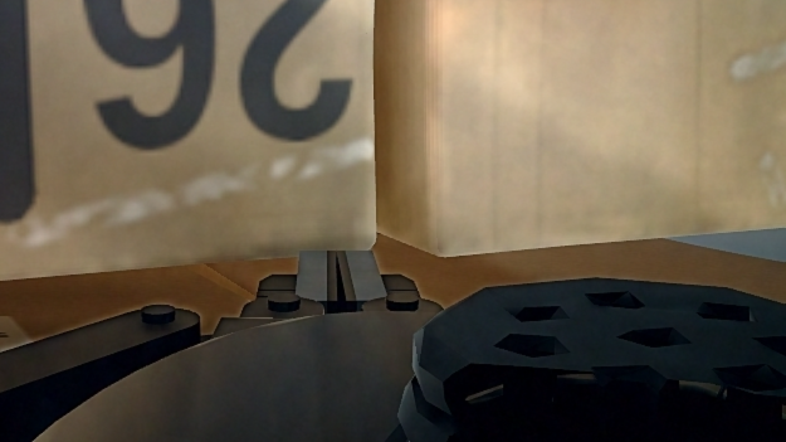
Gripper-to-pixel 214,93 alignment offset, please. Lining the jaws up with pixel 214,93 requires a translation of 2.2 centimetres left and 3.9 centimetres up.
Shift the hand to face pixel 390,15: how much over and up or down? For a straight-on approach to pixel 390,15, shift the end effector 1.2 centimetres right and 5.3 centimetres up.
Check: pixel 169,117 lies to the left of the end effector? Yep
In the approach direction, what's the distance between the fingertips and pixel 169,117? For the fingertips to be even with pixel 169,117, the arm must advance 0.5 centimetres.
